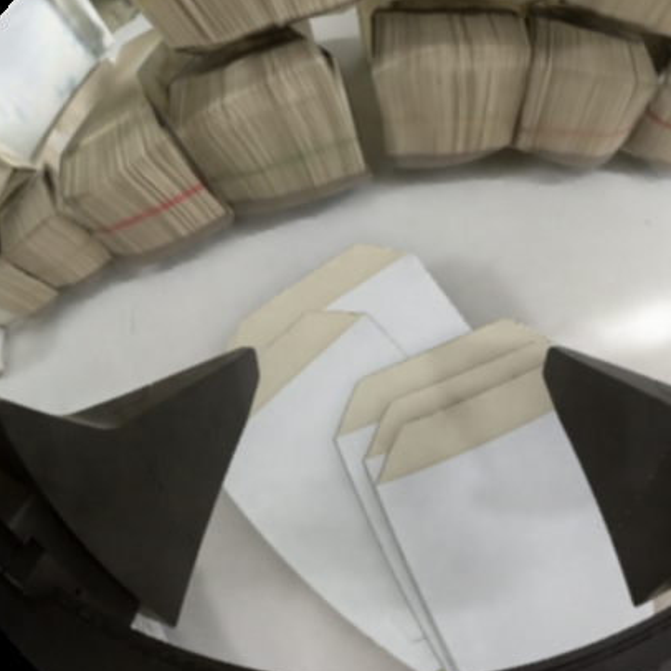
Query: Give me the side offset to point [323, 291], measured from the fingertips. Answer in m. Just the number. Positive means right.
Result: -0.033
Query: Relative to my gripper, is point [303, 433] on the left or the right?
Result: left
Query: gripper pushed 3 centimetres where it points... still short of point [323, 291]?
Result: yes
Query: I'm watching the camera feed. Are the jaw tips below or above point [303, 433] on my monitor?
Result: above
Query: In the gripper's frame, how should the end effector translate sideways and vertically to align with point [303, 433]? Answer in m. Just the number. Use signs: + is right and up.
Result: [-0.039, -0.045]
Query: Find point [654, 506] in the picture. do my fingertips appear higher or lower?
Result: higher
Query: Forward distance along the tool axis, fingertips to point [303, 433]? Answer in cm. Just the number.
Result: 2.3
